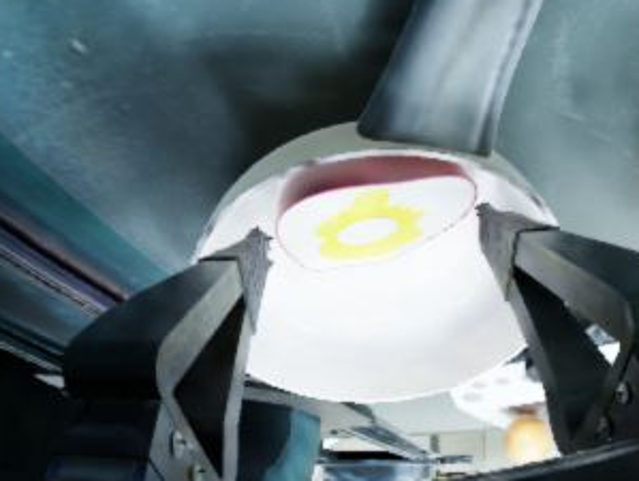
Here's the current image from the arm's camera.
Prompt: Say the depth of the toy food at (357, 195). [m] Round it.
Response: About 0.11 metres

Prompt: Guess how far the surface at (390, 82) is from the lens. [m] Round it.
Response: About 0.10 metres

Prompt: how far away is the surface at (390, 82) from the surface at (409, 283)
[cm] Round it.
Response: About 10 centimetres

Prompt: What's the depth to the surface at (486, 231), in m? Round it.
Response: About 0.14 metres

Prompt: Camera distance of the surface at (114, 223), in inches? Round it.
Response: About 7 inches

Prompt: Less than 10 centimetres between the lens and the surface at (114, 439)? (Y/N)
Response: Y

